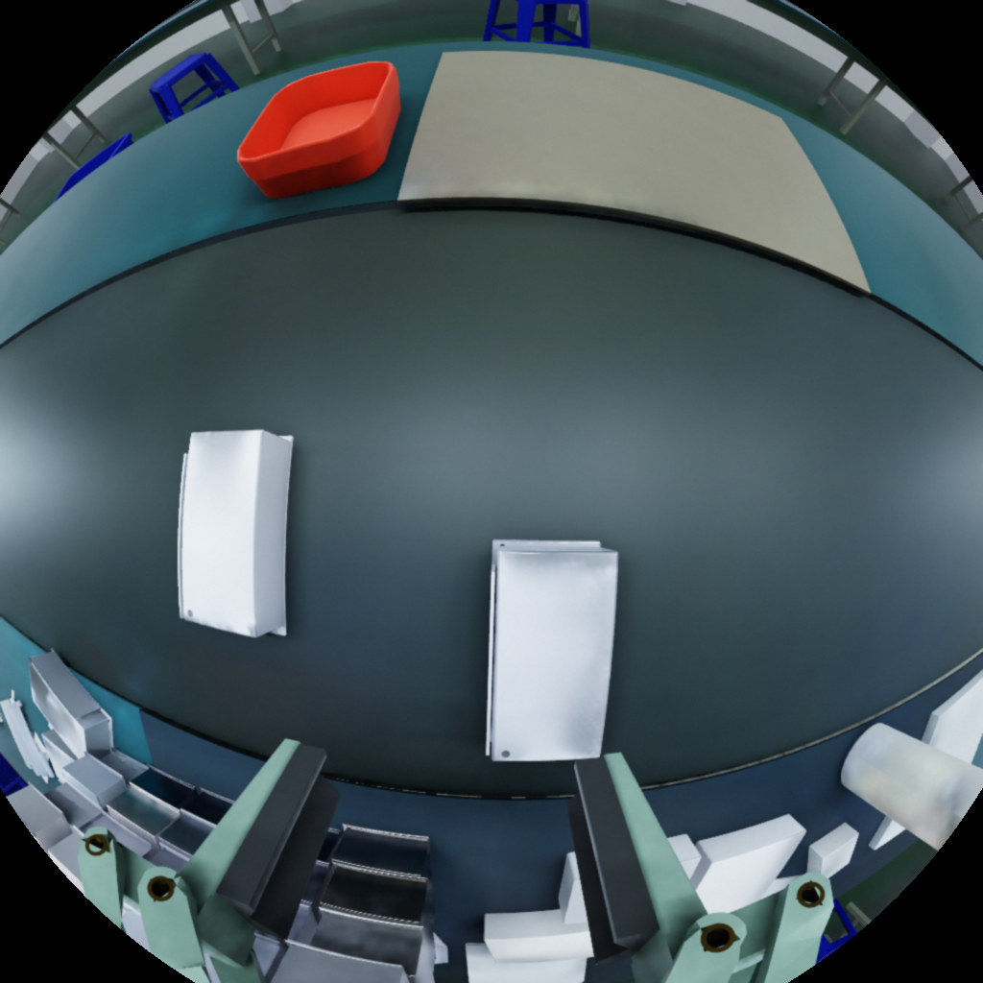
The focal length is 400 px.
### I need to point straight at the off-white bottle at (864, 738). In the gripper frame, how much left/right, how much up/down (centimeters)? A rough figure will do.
right 29 cm / down 12 cm

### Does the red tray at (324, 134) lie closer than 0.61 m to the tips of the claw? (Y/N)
Y

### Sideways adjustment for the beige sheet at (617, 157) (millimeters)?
right 100 mm

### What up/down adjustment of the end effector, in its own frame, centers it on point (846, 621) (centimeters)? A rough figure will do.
down 3 cm

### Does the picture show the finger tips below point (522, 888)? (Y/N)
N

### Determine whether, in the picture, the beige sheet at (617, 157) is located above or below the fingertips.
above

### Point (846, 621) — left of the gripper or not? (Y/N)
N

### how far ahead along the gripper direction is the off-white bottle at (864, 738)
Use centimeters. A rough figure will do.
approx. 5 cm

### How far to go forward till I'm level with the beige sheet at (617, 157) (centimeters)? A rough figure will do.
approx. 15 cm

